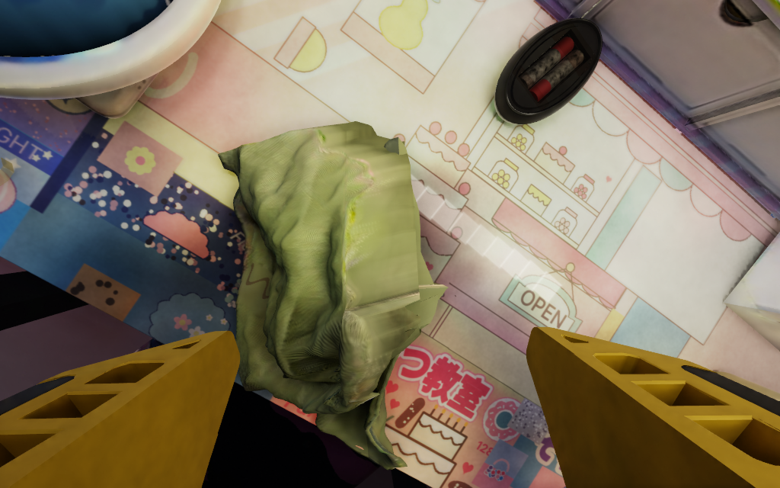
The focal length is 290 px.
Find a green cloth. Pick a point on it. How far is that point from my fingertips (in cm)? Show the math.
Where the fingertips would meet: at (383, 338), depth ≈ 9.5 cm
Green cloth: at (349, 320), depth ≈ 12.7 cm
Forward = object depth − fingertip depth = 12.7 − 9.5 = 3.2 cm
Right of the fingertips ≈ -1.6 cm
Down from the fingertips ≈ 0.3 cm
Total distance = √(forward² + right² + down²) = √(3.2² + (-1.6)² + 0.3²) = 3.6 cm
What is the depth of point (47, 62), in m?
0.127
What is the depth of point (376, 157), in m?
0.170
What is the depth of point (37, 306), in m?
0.329
